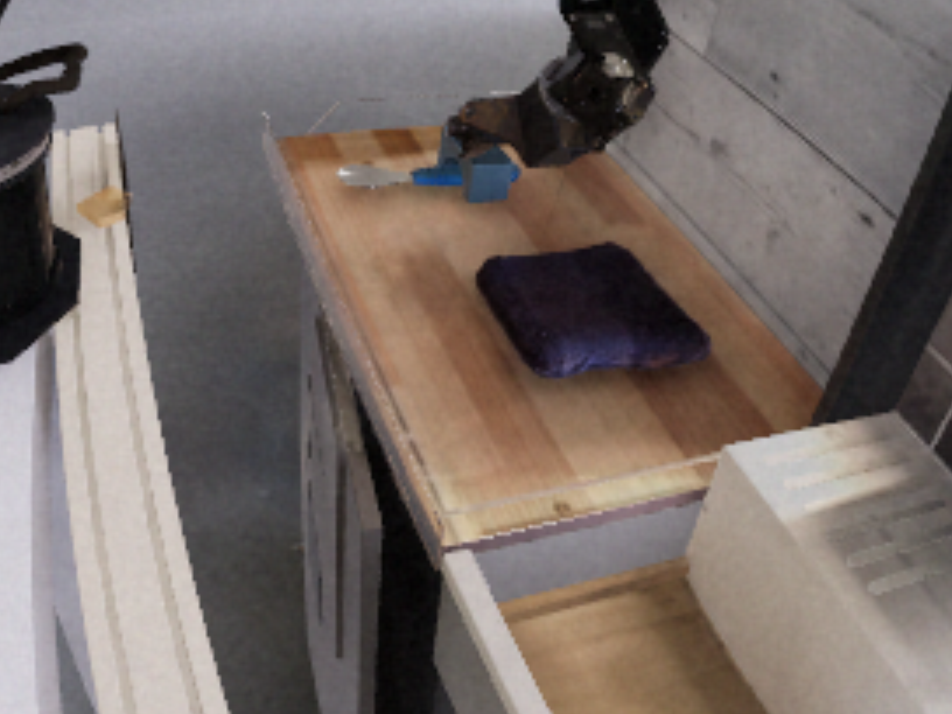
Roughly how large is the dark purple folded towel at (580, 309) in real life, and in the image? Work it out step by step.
Physical span ≈ 10.6 cm
Endpoints: (493, 316), (675, 302)
Apparent span = √((675 - 493)² + (316 - 302)²) = 183 px
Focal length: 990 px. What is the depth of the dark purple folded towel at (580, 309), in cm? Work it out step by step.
Distance = focal length × physical span / apparent span = 990 × 10.6 / 183 = 57.3 cm
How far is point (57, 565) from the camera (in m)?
0.552
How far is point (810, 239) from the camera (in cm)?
55.9
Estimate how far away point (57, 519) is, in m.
0.529
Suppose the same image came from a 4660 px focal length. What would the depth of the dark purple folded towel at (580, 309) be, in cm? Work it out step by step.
Distance = focal length × physical span / apparent span = 4660 × 10.6 / 183 = 269.9 cm
